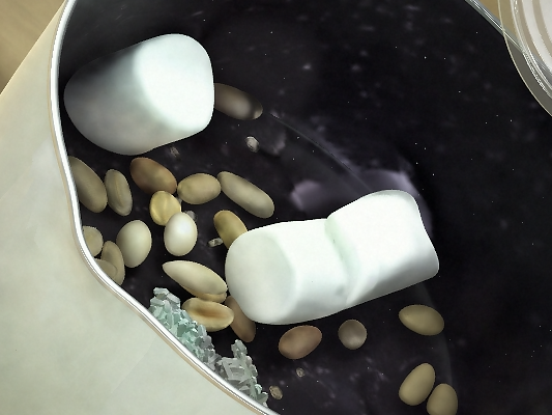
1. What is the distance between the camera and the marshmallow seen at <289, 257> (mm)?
Roughly 659 mm.
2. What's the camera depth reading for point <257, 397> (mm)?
Depth: 646 mm.
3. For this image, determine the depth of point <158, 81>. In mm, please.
I'd estimate 662 mm.
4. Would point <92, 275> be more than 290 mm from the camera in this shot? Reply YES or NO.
YES
